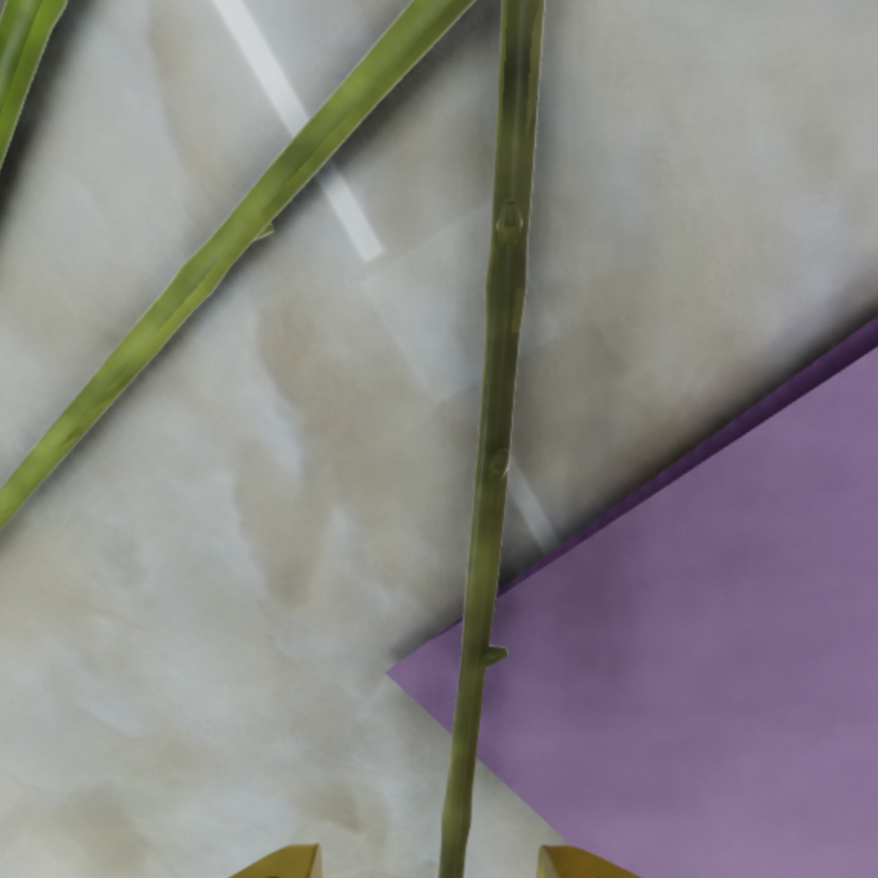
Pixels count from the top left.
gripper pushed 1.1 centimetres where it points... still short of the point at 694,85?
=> Yep
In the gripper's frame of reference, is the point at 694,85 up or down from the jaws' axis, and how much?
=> Up: 10.4 centimetres
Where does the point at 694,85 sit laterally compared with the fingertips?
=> Right: 3.3 centimetres
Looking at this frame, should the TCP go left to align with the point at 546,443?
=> Nope
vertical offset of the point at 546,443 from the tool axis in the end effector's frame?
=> Up: 5.5 centimetres
